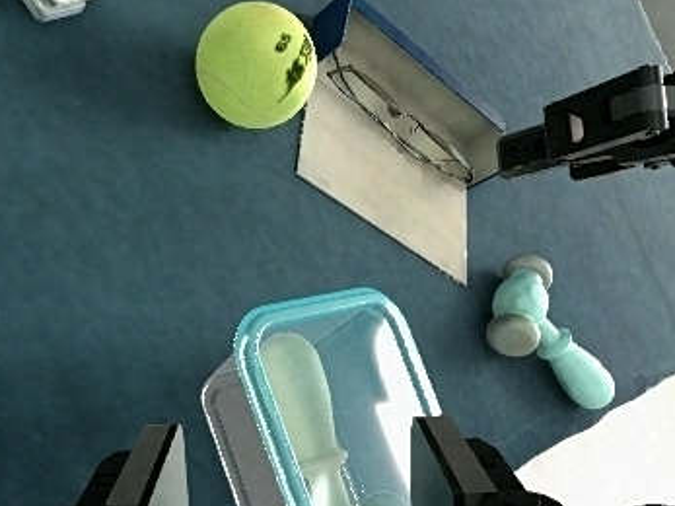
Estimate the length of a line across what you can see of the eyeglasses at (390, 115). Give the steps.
True span: about 13.0 cm
Opposite edges: (336, 69), (469, 182)
Apparent span = sqrt((469 - 336)^2 + (182 - 69)^2) = 175 px
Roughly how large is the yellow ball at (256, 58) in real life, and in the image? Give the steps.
True span: about 6.3 cm
Opposite edges: (256, 2), (256, 127)
Apparent span = 127 - 2 = 125 px
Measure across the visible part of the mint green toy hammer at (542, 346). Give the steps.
True span: about 10.5 cm
Opposite edges: (502, 273), (570, 396)
Apparent span = sqrt((570 - 502)^2 + (396 - 273)^2) = 141 px
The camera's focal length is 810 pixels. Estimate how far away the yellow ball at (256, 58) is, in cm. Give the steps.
Depth = focal length * true span / apparent span = 810 * 6.3 / 125 = 40.8 cm
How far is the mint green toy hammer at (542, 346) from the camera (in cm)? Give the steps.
Depth = focal length * true span / apparent span = 810 * 10.5 / 141 = 60.3 cm
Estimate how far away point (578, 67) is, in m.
0.849
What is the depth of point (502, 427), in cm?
53.8
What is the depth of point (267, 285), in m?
0.438
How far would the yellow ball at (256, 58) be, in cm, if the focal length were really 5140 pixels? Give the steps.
Depth = focal length * true span / apparent span = 5140 * 6.3 / 125 = 259.1 cm
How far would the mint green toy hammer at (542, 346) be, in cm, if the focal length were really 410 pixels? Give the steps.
Depth = focal length * true span / apparent span = 410 * 10.5 / 141 = 30.5 cm
